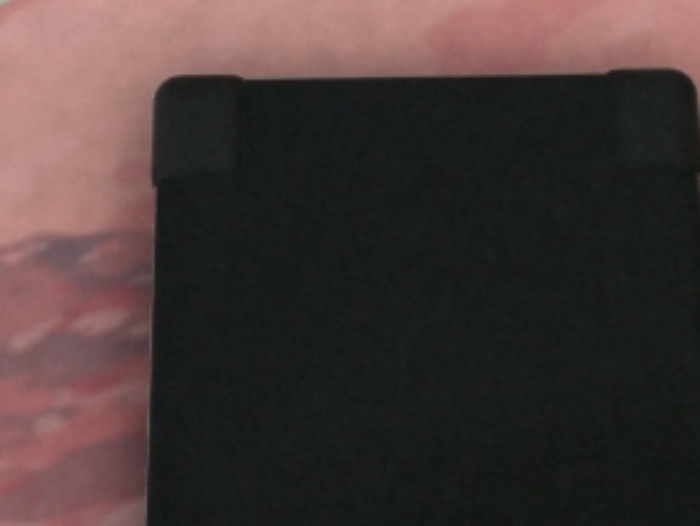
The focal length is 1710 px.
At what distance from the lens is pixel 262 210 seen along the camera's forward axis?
0.795ft

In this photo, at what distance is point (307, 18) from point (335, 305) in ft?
0.210

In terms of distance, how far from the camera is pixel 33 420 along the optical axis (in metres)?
0.259

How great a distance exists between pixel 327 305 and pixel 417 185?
0.072 ft

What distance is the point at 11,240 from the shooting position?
26.9 centimetres

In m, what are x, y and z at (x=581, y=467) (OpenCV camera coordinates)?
(0.031, 0.027, 0.229)

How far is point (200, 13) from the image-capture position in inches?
11.11

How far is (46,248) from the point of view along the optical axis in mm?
269

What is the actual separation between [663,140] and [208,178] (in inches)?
2.59

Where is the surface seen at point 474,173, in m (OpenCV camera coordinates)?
(0.018, -0.013, 0.244)

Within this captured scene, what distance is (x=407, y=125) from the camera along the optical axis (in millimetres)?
247

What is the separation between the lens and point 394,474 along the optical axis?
229 millimetres

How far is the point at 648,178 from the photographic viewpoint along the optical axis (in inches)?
9.58

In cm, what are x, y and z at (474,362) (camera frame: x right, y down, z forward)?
(1.7, 1.4, 23.4)

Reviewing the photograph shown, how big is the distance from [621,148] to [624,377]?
34mm

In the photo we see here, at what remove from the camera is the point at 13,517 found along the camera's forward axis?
25.4cm
